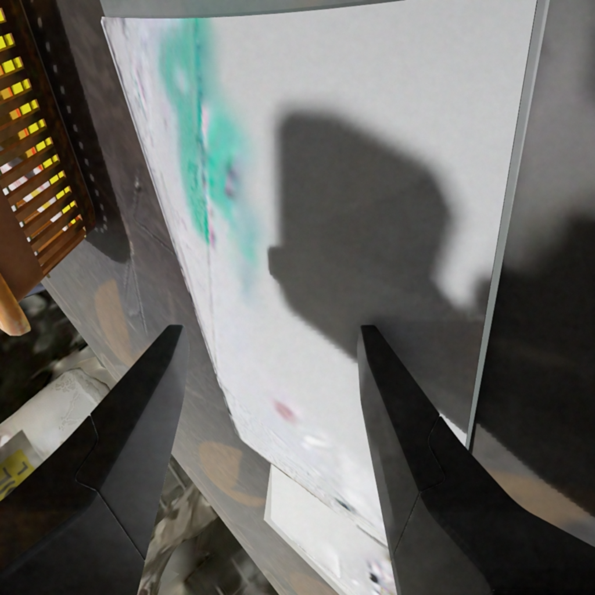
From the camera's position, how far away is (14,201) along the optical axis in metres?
0.187

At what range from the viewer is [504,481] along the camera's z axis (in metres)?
0.132

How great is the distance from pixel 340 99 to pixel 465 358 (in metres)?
0.065

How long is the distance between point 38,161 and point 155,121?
0.076 meters

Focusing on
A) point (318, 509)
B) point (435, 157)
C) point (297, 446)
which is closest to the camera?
point (435, 157)

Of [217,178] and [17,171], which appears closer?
[217,178]

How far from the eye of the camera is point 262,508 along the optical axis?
32.7 centimetres

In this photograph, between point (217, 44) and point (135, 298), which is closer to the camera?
point (217, 44)

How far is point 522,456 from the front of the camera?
0.122 metres

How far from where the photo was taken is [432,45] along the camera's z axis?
77 mm

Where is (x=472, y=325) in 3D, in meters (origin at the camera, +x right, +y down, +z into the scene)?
(0.039, 0.006, 0.103)

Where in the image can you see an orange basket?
(13, 245)

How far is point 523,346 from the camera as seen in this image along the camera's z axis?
0.335 feet

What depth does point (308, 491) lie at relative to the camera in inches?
8.92

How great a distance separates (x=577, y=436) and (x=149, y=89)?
0.147 meters

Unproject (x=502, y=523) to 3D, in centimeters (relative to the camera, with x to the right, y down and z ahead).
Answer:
(3.2, 3.6, 7.3)

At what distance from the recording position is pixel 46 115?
185 mm
